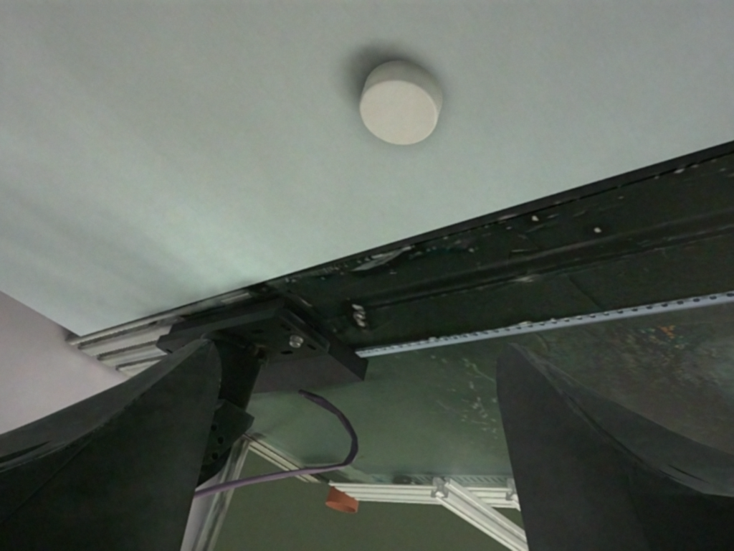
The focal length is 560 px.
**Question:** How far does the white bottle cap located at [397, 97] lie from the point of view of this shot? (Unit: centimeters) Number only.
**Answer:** 28.6

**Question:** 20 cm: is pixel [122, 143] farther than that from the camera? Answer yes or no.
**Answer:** Yes.

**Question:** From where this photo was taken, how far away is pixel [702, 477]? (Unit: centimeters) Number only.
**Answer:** 6.9

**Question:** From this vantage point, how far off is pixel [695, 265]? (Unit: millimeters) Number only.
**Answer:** 355

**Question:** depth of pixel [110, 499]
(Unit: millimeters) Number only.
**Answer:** 92

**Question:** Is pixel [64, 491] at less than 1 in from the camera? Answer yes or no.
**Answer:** No.

